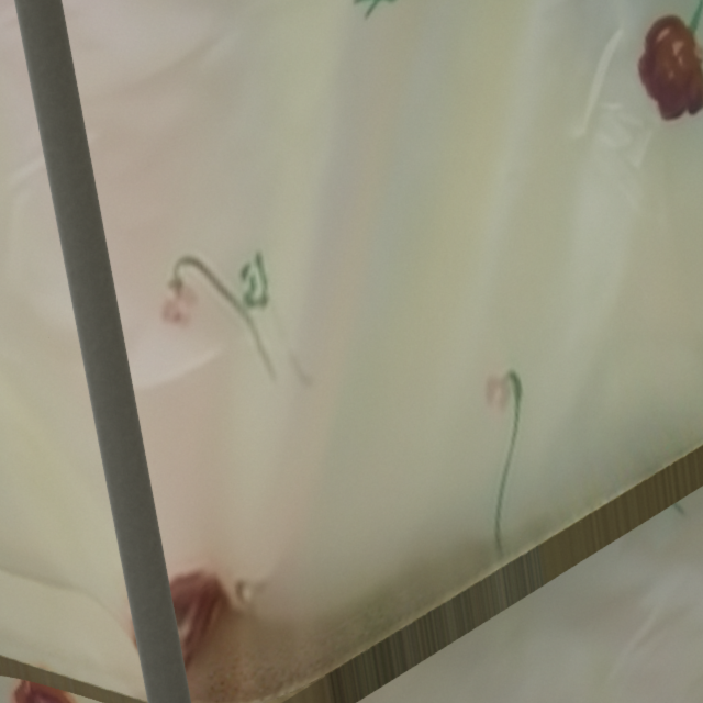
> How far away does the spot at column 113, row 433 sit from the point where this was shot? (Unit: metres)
approx. 1.34m
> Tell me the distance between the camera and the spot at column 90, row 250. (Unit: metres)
approx. 1.31m
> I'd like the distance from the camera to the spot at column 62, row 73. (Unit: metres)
approx. 1.28m
